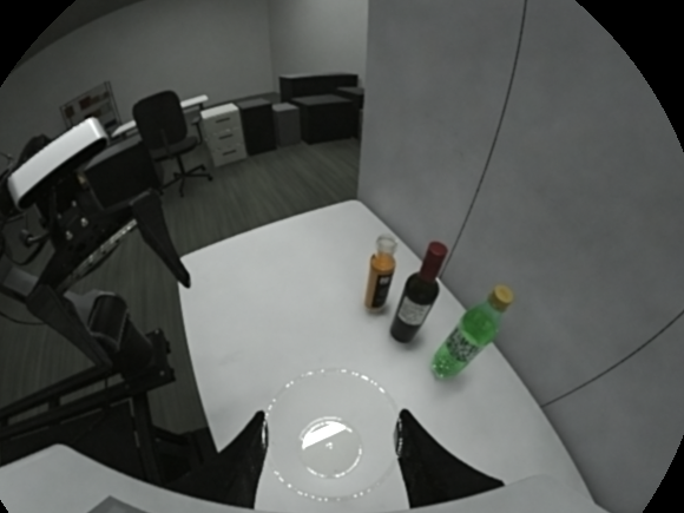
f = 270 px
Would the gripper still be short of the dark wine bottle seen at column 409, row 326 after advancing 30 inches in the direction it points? No.
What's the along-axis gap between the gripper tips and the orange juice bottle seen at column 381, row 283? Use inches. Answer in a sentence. The forward offset of the orange juice bottle seen at column 381, row 283 from the gripper's fingertips along the gripper's axis is 14.4 inches.
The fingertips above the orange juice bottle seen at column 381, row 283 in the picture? No.
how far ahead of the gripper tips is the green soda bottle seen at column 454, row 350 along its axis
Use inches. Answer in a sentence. The axial distance from the jaws to the green soda bottle seen at column 454, row 350 is 9.1 inches.
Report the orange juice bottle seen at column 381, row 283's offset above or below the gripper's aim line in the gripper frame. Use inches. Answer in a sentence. In gripper coordinates, the vertical correction needed to align with the orange juice bottle seen at column 381, row 283 is 0.8 inches down.
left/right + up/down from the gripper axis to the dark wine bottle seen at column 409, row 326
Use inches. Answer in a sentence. The in-plane displacement from the gripper axis to the dark wine bottle seen at column 409, row 326 amounts to 5.9 inches to the right and 3.4 inches down.
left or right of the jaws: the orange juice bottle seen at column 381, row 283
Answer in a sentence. In the photo, the orange juice bottle seen at column 381, row 283 is found to the right of the gripper.
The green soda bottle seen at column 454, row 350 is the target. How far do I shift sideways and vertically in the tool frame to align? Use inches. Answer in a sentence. The sideways and vertical offset from the gripper's axis to the green soda bottle seen at column 454, row 350 is 8.0 inches to the right and 3.7 inches down.
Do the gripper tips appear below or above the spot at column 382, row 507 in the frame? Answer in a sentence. The gripper tips appear above the spot at column 382, row 507 in the frame.
